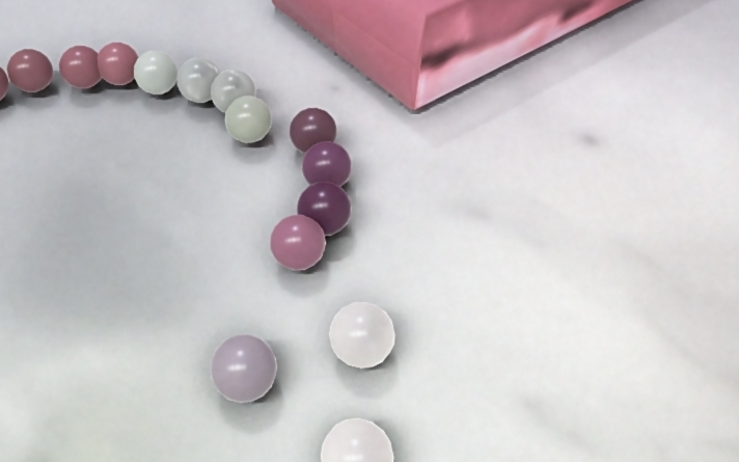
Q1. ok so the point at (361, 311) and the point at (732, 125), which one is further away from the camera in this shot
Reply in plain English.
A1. Between the point at (361, 311) and the point at (732, 125), the greater distance from the camera belongs to the point at (732, 125).

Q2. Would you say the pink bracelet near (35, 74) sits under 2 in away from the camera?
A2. no

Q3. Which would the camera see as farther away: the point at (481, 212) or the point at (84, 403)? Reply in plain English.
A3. In this photo, of the point at (481, 212) and the point at (84, 403), the more distant one is the point at (481, 212).

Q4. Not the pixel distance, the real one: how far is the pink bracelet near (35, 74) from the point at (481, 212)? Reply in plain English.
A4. Between the pink bracelet near (35, 74) and the point at (481, 212), the distance is 2.9 in.

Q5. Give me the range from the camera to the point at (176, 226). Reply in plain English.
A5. The point at (176, 226) sits 3.5 in from the camera.

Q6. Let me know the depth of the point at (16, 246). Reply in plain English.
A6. The photo places the point at (16, 246) at a depth of 3.4 in.

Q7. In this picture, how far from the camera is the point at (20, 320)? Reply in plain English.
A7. The point at (20, 320) appears at a camera distance of 3.1 in.

